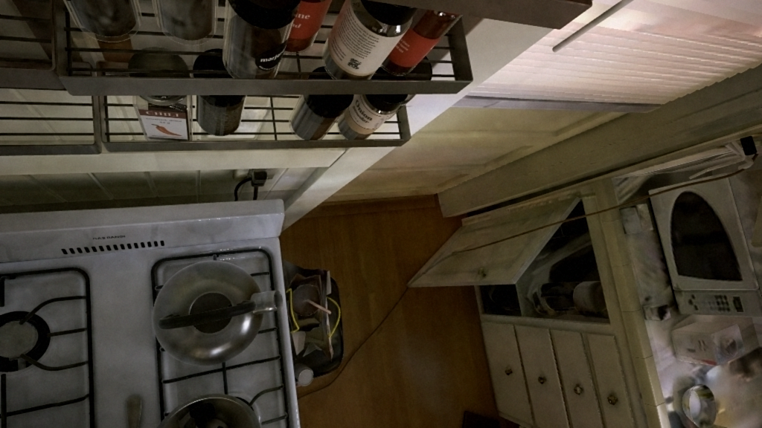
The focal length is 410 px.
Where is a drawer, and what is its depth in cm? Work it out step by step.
Location: (508, 372)
Endpoints: (496, 323), (515, 418)
Size in the image = √((515 − 496)² + (418 − 323)²) = 97 px
Actual size ≈ 45.6 cm
Distance from the camera = focal length × actual size / size in the image = 410 × 45.6 / 97 = 192.7 cm
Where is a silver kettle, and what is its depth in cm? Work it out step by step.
Location: (197, 308)
Endpoints: (171, 277), (249, 344)
Size in the image = √((249 − 171)² + (344 − 277)²) = 103 px
Actual size ≈ 17.9 cm
Distance from the camera = focal length × actual size / size in the image = 410 × 17.9 / 103 = 71.3 cm
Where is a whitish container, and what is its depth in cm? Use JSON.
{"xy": [722, 339], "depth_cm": 128.7}
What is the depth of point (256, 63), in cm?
27.5
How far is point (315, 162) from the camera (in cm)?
74.4
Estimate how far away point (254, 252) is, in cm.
88.5
